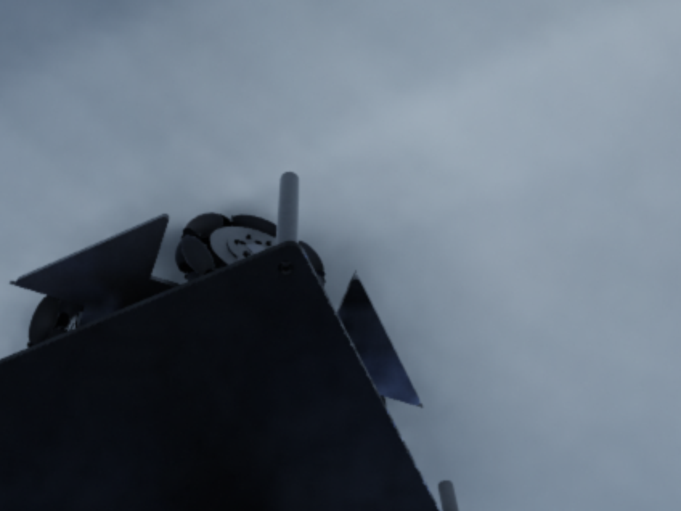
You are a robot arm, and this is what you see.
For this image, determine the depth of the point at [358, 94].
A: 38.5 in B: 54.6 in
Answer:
A
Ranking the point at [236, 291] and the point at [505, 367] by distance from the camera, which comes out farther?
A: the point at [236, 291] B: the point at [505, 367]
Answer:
B
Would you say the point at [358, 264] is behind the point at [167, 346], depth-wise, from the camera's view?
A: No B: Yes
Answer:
B
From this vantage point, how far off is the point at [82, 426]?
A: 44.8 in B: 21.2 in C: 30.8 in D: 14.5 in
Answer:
C
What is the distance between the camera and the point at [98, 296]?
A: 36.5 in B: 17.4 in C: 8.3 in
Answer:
A
